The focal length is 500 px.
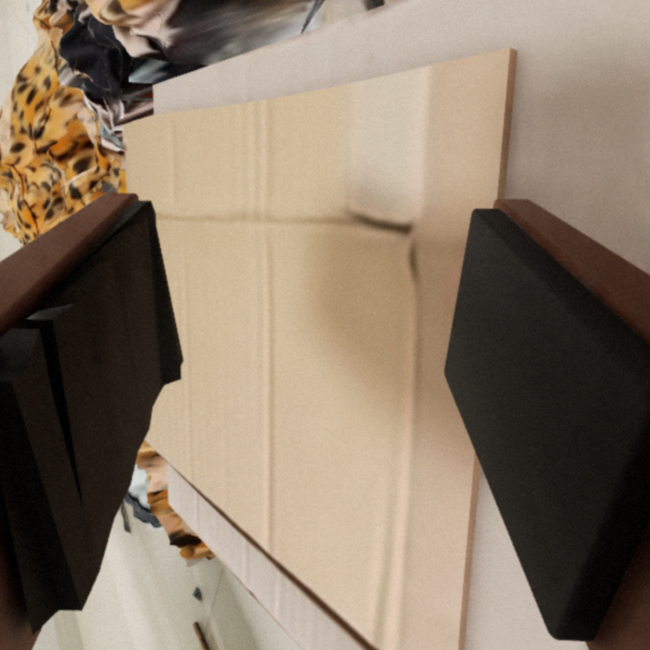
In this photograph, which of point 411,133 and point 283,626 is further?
point 283,626

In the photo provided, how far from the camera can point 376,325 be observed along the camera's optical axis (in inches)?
5.98

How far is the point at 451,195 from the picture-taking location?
0.13 metres

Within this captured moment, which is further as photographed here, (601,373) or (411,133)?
(411,133)

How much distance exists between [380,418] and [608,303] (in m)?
0.12

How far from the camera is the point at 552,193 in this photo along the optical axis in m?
0.11

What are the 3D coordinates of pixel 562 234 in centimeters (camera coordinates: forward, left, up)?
(5.2, -2.4, 1.0)

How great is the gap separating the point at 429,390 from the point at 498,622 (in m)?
0.06

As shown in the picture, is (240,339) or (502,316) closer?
(502,316)

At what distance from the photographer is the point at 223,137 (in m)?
0.19

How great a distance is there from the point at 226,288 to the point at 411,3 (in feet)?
0.42

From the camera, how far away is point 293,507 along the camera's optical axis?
0.20m

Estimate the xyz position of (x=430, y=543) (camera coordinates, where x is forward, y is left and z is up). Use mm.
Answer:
(152, -29, -61)

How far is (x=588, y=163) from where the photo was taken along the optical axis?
0.11 meters

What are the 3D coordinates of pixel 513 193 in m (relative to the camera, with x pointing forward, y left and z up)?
(0.118, -0.043, 0.031)

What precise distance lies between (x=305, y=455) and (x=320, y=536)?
0.095 feet

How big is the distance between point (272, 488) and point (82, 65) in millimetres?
295

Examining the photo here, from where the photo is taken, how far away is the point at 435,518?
149mm

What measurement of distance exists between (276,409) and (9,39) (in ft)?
4.63

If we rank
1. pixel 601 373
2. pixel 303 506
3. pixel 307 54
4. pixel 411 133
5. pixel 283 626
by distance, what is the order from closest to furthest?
pixel 601 373, pixel 411 133, pixel 307 54, pixel 303 506, pixel 283 626

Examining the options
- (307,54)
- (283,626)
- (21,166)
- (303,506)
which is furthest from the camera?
(21,166)

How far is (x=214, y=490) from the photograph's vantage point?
24.7 centimetres

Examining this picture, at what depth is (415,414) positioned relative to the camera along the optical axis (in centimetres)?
14.8
